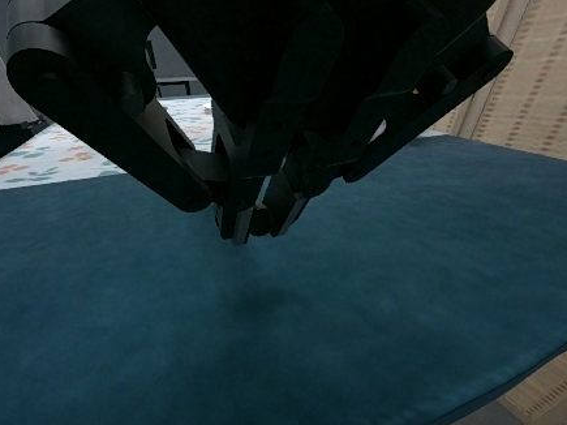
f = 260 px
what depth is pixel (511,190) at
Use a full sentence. The image puts pixel (511,190) at a depth of 292 millimeters.
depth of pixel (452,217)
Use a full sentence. The estimated depth of pixel (452,217) from the camera is 240 millimeters.
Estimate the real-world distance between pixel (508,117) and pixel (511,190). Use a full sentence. The vector from pixel (508,117) to pixel (511,190) has a length of 499 millimeters.
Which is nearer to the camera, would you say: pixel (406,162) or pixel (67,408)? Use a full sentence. Of pixel (406,162) and pixel (67,408), the shallower in depth is pixel (67,408).
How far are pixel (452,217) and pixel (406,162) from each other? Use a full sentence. distance from pixel (452,217) to pixel (406,162) is roughly 150 millimeters
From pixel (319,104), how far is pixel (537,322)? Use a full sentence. The vector from pixel (319,104) to pixel (537,322) has a length of 160 millimeters.
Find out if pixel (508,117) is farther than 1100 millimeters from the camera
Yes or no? no
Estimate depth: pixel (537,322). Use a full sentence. The distance from the camera to pixel (537,322) is 140 millimeters.
